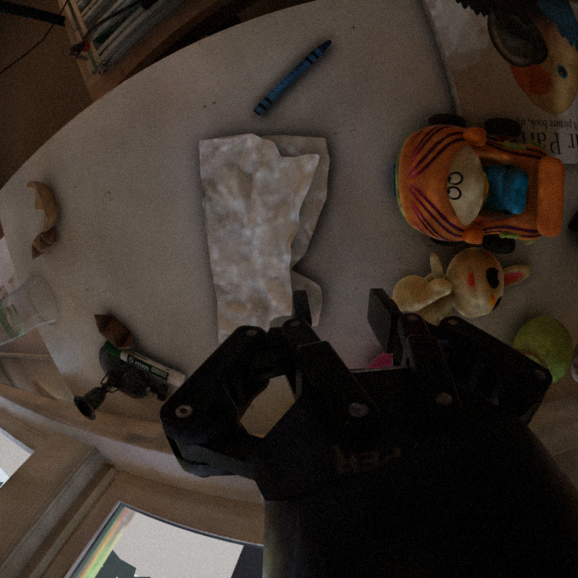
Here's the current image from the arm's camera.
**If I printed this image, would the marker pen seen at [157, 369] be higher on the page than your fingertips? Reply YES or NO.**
NO

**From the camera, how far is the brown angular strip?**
~298 mm

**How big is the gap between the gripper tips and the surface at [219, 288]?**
~137 mm

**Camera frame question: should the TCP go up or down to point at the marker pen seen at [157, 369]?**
Down

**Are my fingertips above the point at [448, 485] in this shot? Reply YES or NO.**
YES

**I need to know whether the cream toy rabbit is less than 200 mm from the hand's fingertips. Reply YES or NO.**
YES

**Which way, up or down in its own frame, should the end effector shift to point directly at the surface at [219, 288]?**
Down

